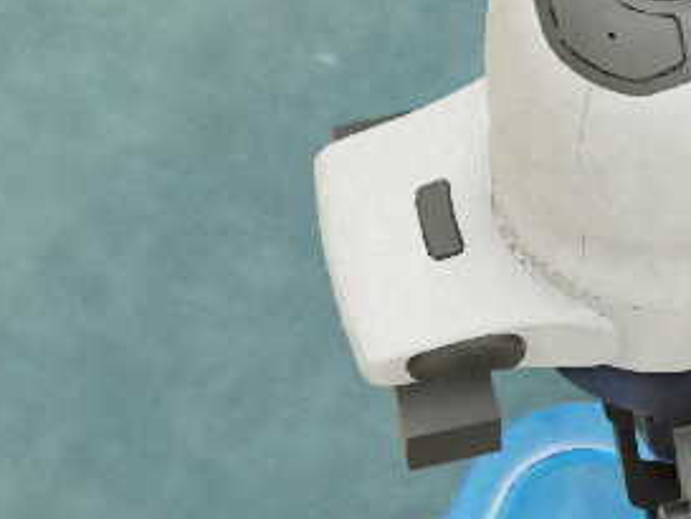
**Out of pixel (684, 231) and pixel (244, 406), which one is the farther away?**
pixel (244, 406)

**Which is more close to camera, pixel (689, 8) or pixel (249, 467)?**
pixel (689, 8)

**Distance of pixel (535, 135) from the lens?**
1.45 m

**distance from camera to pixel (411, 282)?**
1.54 m

